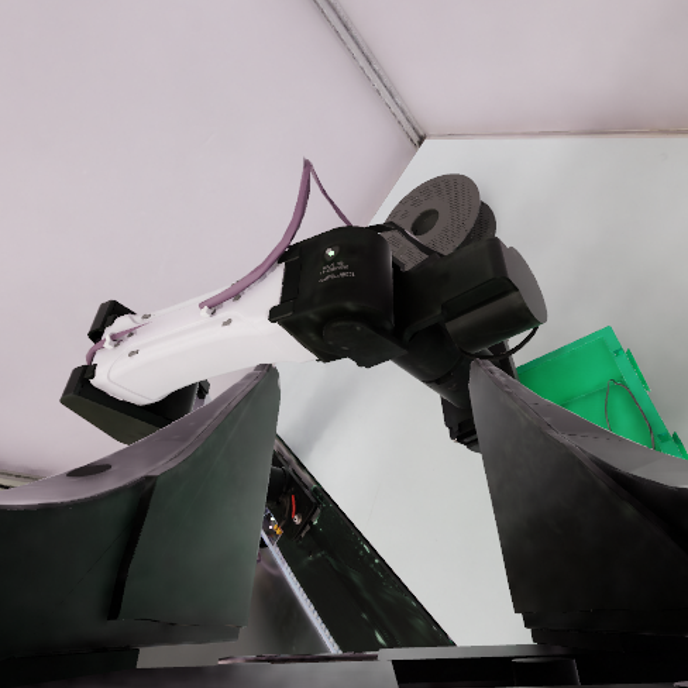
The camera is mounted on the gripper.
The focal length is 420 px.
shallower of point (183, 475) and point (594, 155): point (183, 475)
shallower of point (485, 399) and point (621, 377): point (485, 399)
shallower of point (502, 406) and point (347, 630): point (502, 406)
